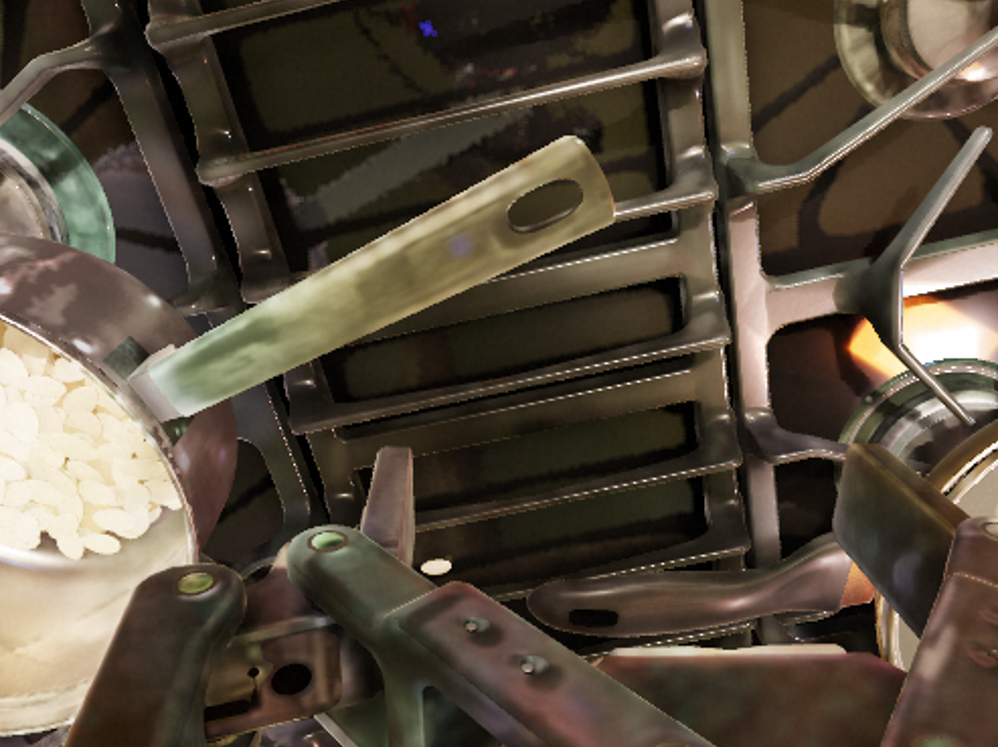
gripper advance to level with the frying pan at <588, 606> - 12 cm.
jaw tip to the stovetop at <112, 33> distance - 26 cm.
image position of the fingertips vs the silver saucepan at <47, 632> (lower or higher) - Higher.
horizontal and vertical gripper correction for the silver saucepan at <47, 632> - Left 21 cm; down 14 cm.
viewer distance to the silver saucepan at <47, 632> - 34 cm.
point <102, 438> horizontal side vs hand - Left.
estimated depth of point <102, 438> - 34 cm.
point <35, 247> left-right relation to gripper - Left.
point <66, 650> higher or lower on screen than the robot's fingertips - Lower.
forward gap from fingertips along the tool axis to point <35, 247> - 14 cm.
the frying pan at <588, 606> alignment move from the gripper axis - Right 2 cm; down 12 cm.
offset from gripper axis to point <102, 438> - Left 19 cm; down 7 cm.
